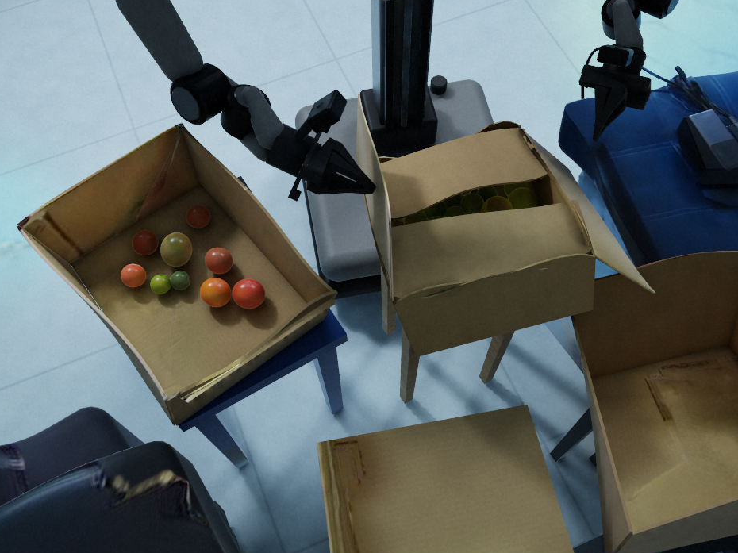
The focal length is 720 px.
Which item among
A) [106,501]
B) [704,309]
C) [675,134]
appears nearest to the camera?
[106,501]

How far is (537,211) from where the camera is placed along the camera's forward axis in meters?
1.026

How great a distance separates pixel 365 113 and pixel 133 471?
94.6cm

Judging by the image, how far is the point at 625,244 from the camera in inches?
53.13

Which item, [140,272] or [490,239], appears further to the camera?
[140,272]

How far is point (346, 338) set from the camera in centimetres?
118.7

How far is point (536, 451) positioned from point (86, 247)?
811 millimetres

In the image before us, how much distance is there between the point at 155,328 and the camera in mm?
1175

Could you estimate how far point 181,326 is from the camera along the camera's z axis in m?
1.175

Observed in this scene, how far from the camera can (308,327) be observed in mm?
1152

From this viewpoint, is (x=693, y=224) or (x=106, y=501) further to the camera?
(x=693, y=224)

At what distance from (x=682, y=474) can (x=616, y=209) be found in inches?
18.57

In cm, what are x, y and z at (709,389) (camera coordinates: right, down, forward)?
(54.2, 18.0, 115.2)

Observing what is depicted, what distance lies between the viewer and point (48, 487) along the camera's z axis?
3.296 ft

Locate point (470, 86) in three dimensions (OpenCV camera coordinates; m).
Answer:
(0.249, -0.465, 1.762)

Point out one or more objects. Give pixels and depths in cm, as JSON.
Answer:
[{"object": "open brown cardboard box", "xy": [497, 293], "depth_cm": 96.0}, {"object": "large brownish green tomato", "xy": [178, 254], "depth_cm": 118.2}, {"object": "blue stool", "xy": [306, 347], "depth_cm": 116.2}]

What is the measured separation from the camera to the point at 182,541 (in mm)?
1002

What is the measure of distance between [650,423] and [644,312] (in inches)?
6.93
